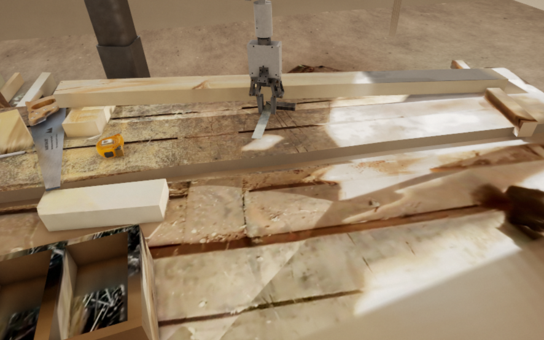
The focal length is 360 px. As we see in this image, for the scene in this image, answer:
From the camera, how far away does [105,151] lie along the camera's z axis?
987 millimetres

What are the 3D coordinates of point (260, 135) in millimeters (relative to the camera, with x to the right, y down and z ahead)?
(-32, -97, 1022)

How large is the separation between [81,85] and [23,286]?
70.2 cm

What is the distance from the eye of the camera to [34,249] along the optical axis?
65.2cm

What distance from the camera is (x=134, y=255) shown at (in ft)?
2.075

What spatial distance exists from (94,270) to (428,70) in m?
1.195

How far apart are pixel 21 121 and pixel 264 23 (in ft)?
2.359

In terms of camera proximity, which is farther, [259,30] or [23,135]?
[23,135]

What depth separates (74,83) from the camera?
1168 millimetres

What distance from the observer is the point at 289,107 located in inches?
44.35

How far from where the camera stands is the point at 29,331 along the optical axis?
59.5cm

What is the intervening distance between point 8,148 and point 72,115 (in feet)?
0.603

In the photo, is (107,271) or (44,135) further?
(44,135)

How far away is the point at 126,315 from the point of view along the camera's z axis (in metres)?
0.610

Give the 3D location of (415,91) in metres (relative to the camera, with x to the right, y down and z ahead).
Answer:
(0.491, -0.270, 1.206)

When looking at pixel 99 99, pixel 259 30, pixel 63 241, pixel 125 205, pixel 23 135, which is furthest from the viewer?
pixel 99 99

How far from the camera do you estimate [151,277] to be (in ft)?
2.306
